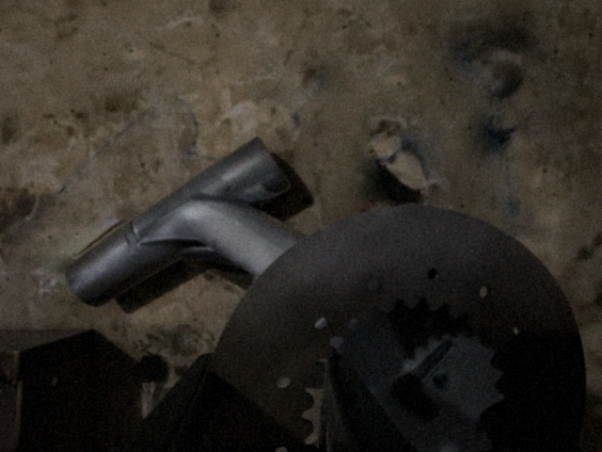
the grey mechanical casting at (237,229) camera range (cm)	31.3
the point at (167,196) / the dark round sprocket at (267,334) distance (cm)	27.8
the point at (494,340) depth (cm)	9.6
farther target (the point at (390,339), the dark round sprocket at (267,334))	point at (390,339)
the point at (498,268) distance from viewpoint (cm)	9.6
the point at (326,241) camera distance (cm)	9.0
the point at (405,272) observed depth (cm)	9.3
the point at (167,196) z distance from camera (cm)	33.8
